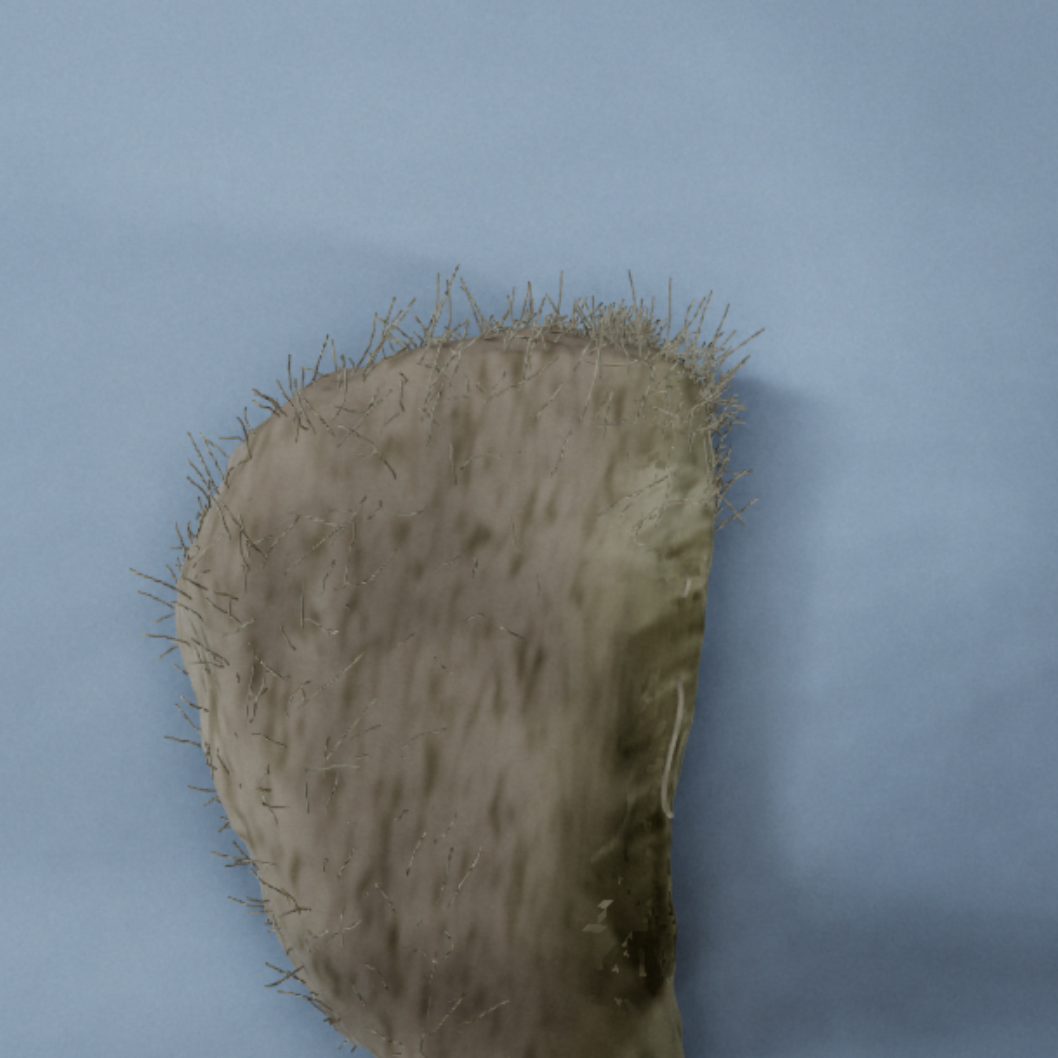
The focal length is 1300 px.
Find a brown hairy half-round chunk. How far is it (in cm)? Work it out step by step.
Pixel: (506, 683)
Endpoints: (193, 686), (694, 712)
Apparent span = sqrt((694 - 193)**2 + (712 - 686)**2) = 502 px
True span ~ 5.3 cm
Depth = focal length * true span / apparent span = 1300 * 5.3 / 502 = 13.7 cm
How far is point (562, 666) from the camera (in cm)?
13.9
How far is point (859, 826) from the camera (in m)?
0.164
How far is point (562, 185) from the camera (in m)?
0.176
